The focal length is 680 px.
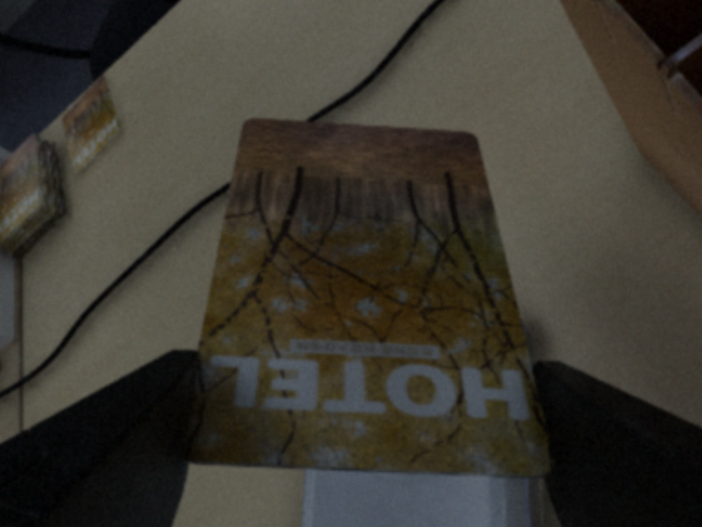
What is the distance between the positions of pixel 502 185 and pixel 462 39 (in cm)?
9.4

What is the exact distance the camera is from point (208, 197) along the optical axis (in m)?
0.40

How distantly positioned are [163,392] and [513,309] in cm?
6.3

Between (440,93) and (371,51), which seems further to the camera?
(371,51)

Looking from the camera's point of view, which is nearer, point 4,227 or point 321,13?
point 321,13

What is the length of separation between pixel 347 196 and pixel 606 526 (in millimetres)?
76

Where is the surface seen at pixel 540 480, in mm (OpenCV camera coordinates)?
(65, 74, 238)

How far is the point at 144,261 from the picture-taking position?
1.395 ft

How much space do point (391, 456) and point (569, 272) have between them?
0.609 ft

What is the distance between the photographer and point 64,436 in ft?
0.23

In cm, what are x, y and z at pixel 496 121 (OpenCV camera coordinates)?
(6.7, -6.6, 31.2)

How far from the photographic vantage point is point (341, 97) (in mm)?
369

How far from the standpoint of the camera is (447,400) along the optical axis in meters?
0.11

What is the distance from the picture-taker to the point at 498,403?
106mm

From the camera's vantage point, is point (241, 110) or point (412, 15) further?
point (241, 110)

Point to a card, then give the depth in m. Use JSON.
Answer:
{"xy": [402, 232], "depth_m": 0.132}

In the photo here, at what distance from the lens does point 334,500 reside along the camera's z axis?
25.4cm

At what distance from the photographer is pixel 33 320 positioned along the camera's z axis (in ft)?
1.55
